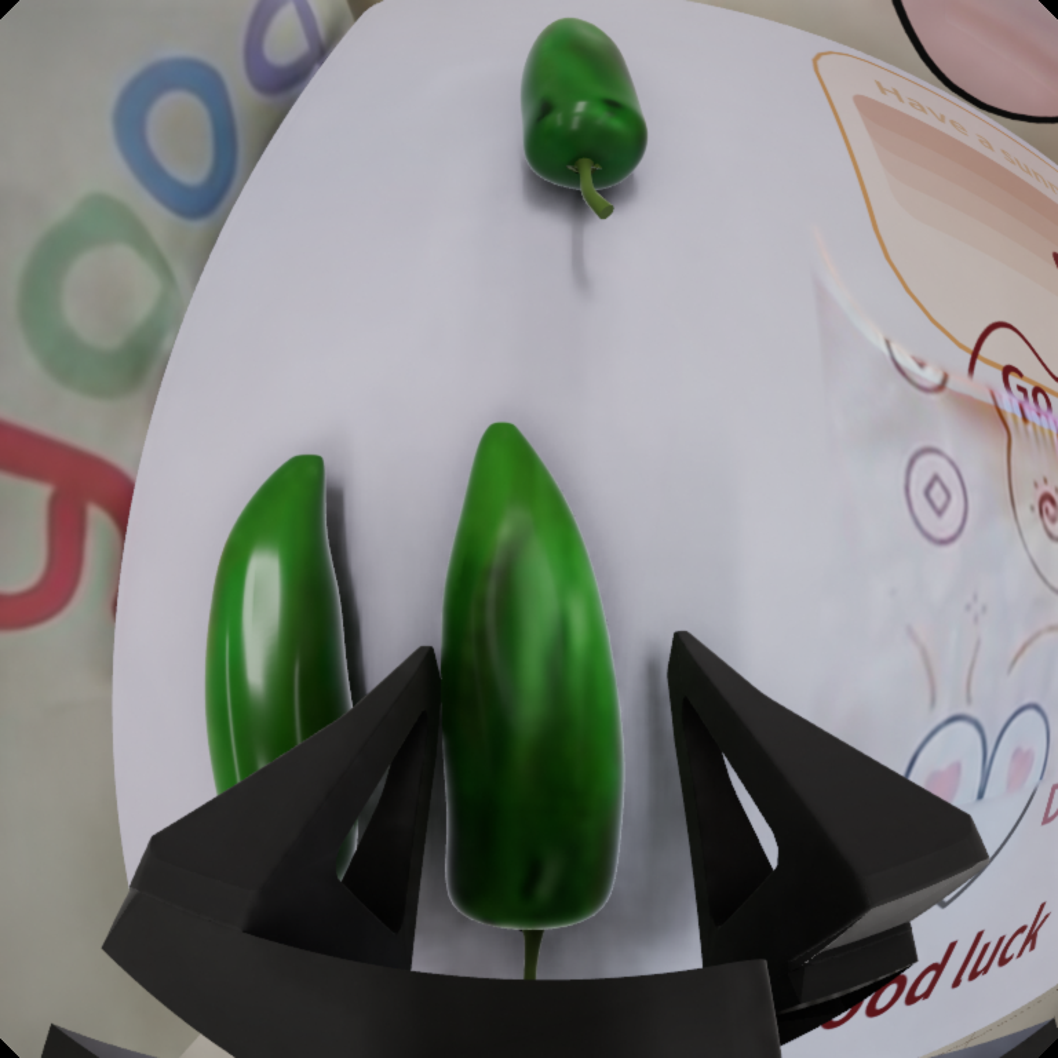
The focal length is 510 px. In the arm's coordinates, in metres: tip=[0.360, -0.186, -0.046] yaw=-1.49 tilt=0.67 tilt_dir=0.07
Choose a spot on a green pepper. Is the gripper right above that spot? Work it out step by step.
Green pepper: at (606, 123)
Where the gripper would land: (552, 650)
Gap right in the picture ≈ 0.022 m
Gap up in the picture ≈ 0.153 m
Picture right, in the arm's axes = (cos(yaw), sin(yaw)) = (cos(-1.49), sin(-1.49)) = (0.081, -0.997)
Picture up, in the arm's axes = (-sin(yaw), cos(yaw)) = (0.997, 0.081)
Move = gap right × picture right + gap up × picture up = 0.022 × (0.081, -0.997) + 0.153 × (0.997, 0.081) = (0.154, -0.010) m
Target = tip + move = (0.360, -0.186) + (0.154, -0.010) = (0.514, -0.196) m
Distance to move = √(0.154² + (-0.010)²) = 0.154 m
Lined up (within 0.02 m)? 0.154 ≥ 0.02, so no
